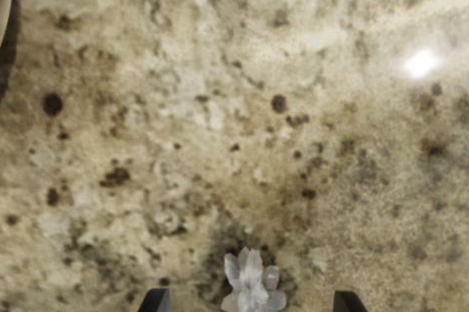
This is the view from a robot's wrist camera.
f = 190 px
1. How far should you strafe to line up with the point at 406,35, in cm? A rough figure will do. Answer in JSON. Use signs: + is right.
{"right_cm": 6}
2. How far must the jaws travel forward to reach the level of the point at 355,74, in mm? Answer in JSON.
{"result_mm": 16}
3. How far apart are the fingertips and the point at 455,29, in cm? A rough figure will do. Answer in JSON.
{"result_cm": 13}
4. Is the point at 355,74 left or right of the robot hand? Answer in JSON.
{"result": "right"}
